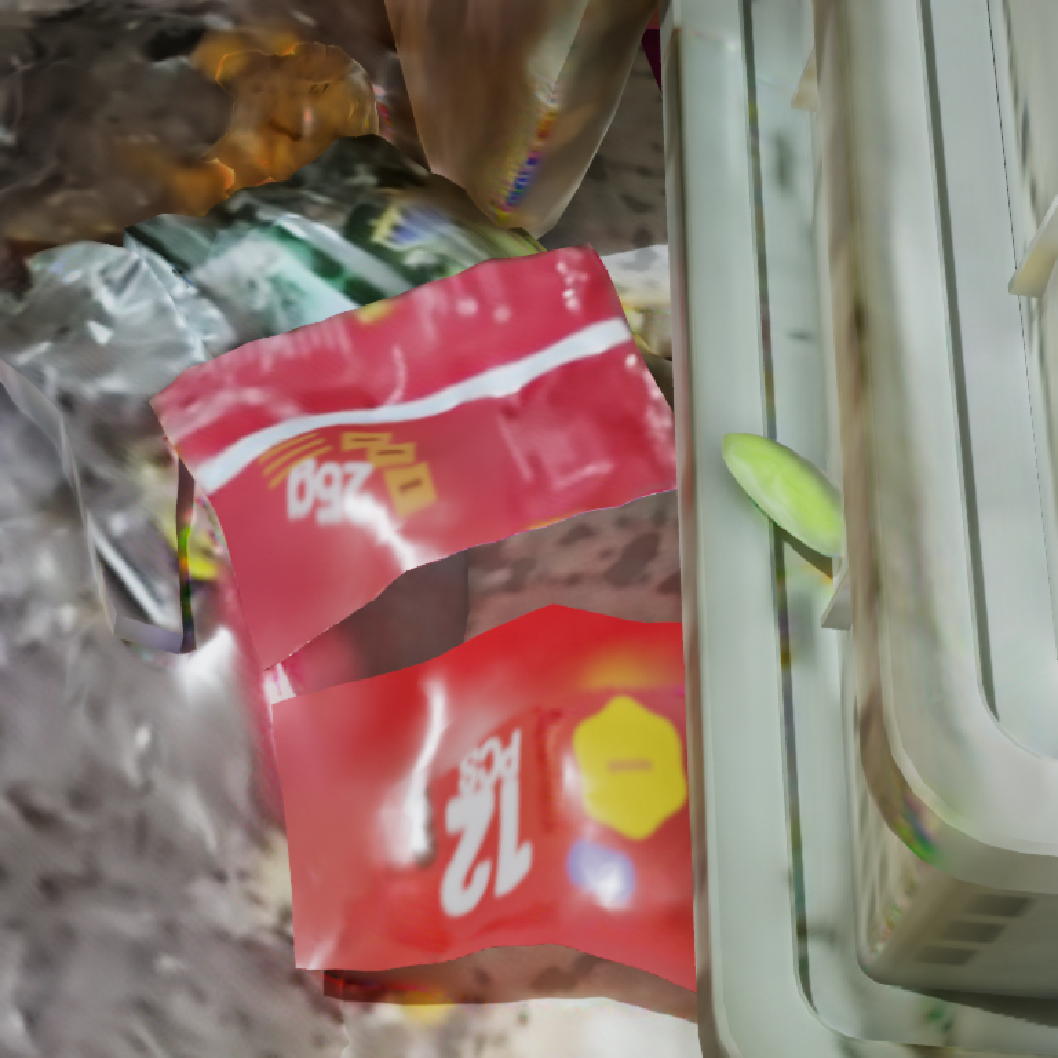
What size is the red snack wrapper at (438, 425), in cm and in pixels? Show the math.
True size ≈ 14.6 cm
Opposite edges: (220, 522), (633, 339)
Size in pixels = √((633 - 220)² + (522 - 339)²) = 452 px
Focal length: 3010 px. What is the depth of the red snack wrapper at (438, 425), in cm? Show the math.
Depth = focal length × true size / size in pixels = 3010 × 14.6 / 452 = 97.2 cm
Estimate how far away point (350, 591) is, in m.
0.949
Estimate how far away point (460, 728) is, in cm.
95.5
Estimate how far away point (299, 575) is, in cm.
95.5
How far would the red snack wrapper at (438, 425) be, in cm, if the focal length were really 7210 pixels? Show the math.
Depth = focal length × true size / size in pixels = 7210 × 14.6 / 452 = 232.9 cm
